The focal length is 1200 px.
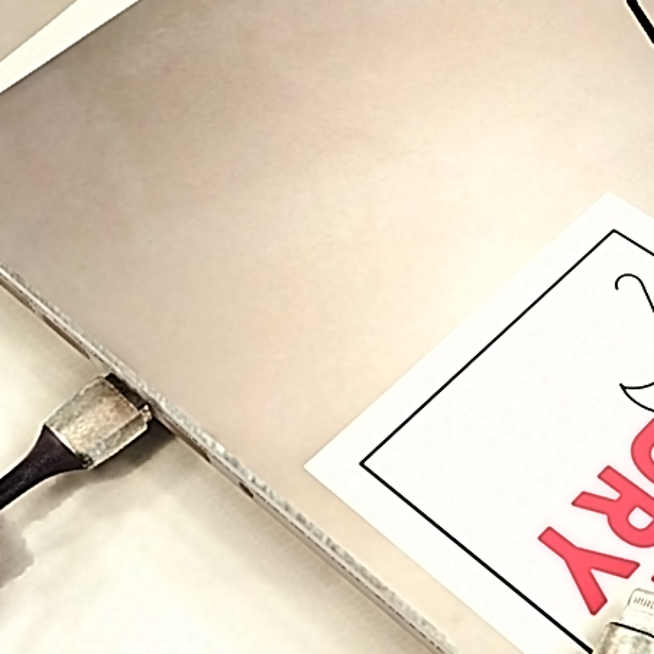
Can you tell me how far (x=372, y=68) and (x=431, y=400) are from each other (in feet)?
0.311

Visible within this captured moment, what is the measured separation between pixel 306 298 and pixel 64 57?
10.1 cm

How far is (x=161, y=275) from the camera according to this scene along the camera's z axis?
0.837 ft

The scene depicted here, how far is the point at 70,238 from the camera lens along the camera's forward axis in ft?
0.869

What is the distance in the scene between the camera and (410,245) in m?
0.252

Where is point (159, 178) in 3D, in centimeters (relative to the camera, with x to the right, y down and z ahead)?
(-3.7, -3.3, 27.2)

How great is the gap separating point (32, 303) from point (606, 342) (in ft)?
0.404

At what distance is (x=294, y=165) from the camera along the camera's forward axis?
0.270 meters

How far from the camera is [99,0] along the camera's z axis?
0.350 meters

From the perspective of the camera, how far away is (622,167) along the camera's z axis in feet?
0.844

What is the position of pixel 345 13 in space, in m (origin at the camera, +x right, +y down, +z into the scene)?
(0.005, -0.076, 0.299)

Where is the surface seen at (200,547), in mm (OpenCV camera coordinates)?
(-25, 44, 241)

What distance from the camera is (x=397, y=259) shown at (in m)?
0.250

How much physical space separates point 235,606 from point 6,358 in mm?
84

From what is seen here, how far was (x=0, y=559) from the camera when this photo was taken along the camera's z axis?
0.245m

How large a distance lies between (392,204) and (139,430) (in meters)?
0.071

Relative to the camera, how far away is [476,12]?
293mm
